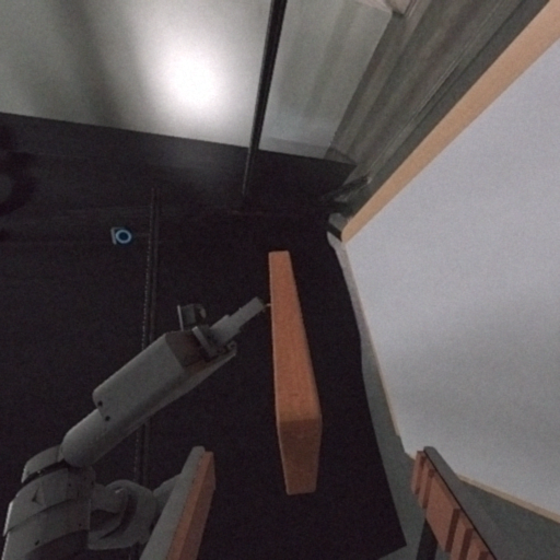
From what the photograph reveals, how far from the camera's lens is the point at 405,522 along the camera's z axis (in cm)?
121.9

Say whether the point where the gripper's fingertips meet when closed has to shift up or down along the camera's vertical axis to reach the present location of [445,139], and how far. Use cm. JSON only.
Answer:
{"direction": "up", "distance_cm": 30.8}

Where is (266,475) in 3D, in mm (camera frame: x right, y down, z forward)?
(-72, 1028, 1170)

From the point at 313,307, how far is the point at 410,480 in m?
1.037

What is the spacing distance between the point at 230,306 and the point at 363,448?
1185 mm

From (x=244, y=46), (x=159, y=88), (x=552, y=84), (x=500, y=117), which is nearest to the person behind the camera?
(x=552, y=84)

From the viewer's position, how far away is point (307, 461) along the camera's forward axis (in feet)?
0.412

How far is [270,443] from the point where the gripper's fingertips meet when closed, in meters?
1.430

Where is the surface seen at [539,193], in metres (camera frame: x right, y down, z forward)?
(0.312, -0.105, 0.267)

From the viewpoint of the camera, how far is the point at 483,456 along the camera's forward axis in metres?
0.334

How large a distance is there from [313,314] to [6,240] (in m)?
1.780

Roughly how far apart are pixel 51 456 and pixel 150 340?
0.715 metres

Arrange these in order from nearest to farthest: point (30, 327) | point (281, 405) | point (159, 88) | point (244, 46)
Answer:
point (281, 405) → point (30, 327) → point (244, 46) → point (159, 88)

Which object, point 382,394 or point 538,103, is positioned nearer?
point 538,103

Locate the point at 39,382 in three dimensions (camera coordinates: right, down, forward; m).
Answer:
(-1.056, 0.450, 0.977)

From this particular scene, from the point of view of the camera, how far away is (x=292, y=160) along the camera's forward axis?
135.1 cm

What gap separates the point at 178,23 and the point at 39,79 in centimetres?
74.2

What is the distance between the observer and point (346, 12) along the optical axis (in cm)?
105.1

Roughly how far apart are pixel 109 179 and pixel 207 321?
976mm

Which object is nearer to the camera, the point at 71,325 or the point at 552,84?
the point at 552,84

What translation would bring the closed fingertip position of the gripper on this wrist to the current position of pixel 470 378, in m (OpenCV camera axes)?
(0.287, 0.090, 0.270)

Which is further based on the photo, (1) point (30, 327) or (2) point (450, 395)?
(1) point (30, 327)

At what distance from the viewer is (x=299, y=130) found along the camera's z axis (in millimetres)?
1528

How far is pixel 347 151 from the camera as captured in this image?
1560 mm

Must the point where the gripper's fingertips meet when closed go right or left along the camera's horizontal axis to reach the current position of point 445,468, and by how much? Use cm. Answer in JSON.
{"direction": "right", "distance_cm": 4.0}

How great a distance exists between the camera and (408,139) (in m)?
1.096

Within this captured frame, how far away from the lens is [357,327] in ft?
5.011
